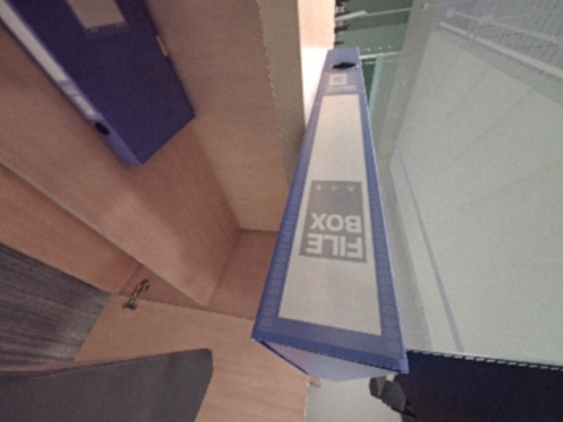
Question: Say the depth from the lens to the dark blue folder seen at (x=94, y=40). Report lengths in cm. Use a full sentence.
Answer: The depth of the dark blue folder seen at (x=94, y=40) is 33.5 centimetres.

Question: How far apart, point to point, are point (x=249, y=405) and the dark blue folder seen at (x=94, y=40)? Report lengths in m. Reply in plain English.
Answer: Straight-line distance, point (x=249, y=405) to the dark blue folder seen at (x=94, y=40): 0.884 metres.

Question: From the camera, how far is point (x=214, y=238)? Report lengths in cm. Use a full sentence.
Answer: Relative to the camera, point (x=214, y=238) sits at a depth of 75.9 centimetres.

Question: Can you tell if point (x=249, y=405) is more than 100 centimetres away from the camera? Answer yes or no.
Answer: no

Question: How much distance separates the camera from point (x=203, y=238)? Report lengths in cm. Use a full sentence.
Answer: The z-distance from the camera to point (x=203, y=238) is 69.7 centimetres.

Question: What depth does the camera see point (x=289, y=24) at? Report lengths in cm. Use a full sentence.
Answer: The camera is separated from point (x=289, y=24) by 8.9 centimetres.

